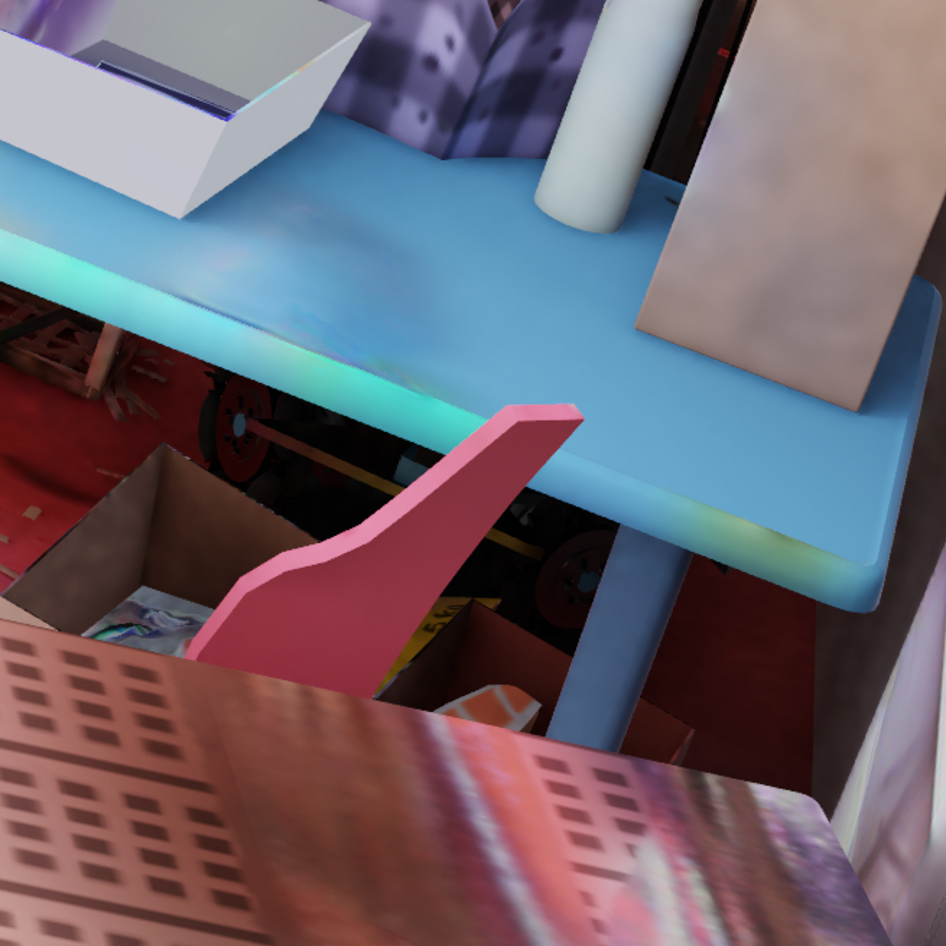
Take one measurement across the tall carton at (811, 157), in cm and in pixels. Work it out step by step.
Real span ≈ 17.1 cm
Endpoints: (712, 120), (941, 207)
Span in pixels = √((941 − 712)² + (207 − 120)²) = 245 px
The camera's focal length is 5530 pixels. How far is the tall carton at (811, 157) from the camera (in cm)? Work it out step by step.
Depth = focal length × real span ÷ span in pixels = 5530 × 17.1 ÷ 245 = 386.0 cm
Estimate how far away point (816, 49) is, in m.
3.824
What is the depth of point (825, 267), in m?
3.881
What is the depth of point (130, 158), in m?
3.831
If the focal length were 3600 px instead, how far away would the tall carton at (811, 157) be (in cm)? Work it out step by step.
Depth = focal length × real span ÷ span in pixels = 3600 × 17.1 ÷ 245 = 251.3 cm
